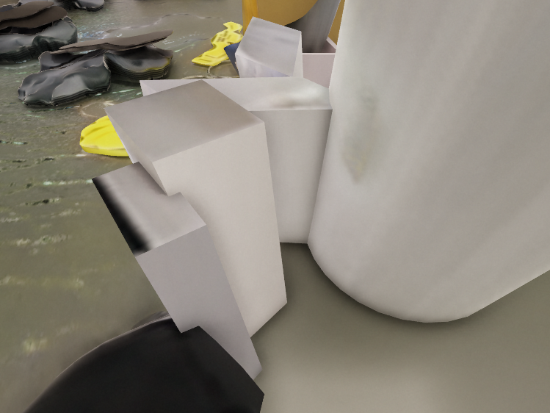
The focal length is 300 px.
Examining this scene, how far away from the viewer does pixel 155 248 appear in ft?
0.27

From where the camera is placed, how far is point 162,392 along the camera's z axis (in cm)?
8.0

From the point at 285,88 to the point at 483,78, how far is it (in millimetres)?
81

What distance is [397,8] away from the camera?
8.8 centimetres

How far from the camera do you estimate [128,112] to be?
0.11 metres

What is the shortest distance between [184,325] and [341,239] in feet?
0.29

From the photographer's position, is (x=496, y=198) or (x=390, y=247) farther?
(x=390, y=247)

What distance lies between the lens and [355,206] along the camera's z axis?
13.5cm

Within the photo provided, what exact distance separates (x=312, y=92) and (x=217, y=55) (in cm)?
29.9

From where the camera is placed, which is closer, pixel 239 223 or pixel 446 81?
pixel 446 81

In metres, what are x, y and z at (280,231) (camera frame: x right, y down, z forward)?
(0.003, 0.017, 0.190)

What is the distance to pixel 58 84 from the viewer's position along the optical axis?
31.2cm

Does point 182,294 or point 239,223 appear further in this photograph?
point 239,223

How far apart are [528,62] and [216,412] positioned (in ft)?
0.36

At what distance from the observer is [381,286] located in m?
0.15

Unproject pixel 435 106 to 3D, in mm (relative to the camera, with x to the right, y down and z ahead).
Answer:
(43, -27, 90)

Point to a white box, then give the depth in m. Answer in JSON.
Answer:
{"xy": [164, 225], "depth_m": 0.088}

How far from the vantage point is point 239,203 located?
0.11m
